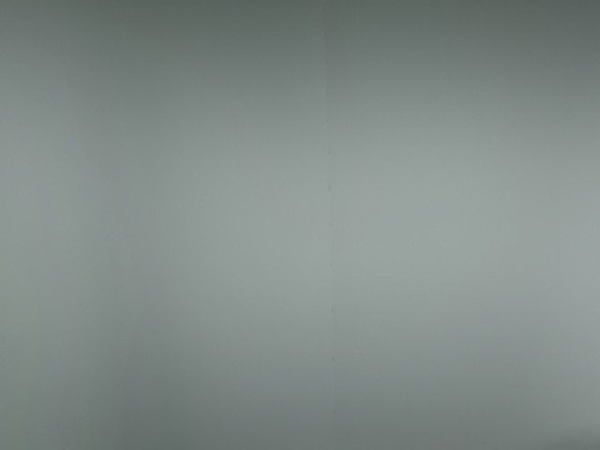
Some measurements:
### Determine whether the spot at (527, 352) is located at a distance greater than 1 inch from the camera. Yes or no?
Yes.

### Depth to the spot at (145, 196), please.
Roughly 3 inches.

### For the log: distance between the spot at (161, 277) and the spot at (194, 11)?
Roughly 1 inch.

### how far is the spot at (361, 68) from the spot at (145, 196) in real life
Roughly 1 inch.

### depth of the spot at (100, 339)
Roughly 3 inches.

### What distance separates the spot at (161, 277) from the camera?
Roughly 3 inches.

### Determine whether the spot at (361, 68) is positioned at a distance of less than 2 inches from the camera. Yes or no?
No.

